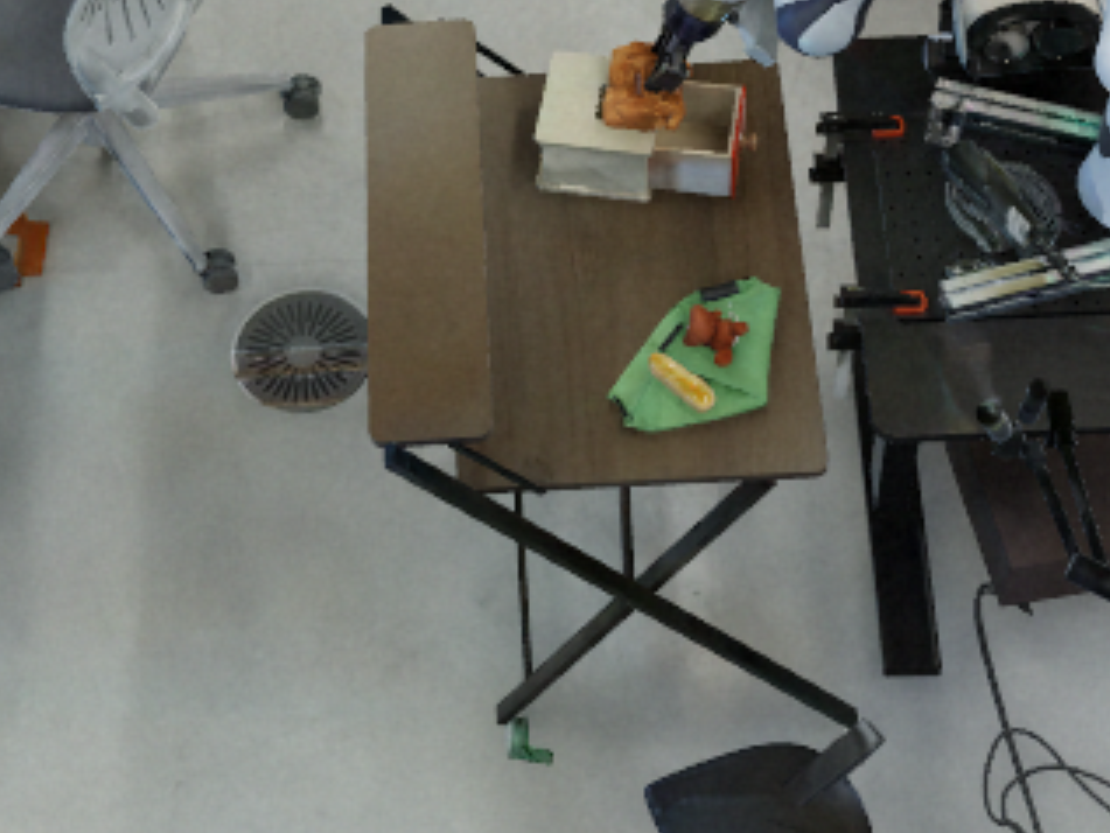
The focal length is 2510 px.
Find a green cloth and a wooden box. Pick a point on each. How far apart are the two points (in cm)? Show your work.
Green cloth: at (649, 393), depth: about 307.8 cm
Wooden box: at (716, 134), depth: about 328.2 cm
Difference across the image: about 34.3 cm
Depth difference = 328.2 - 307.8 = 20.4 cm
Straight-line distance = sqrt(difference across the image^2 + depth difference^2) = sqrt(34.3^2 + 20.4^2) = 39.9 cm
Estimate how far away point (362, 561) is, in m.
3.79
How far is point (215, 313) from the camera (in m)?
4.07
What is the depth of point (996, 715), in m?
3.56
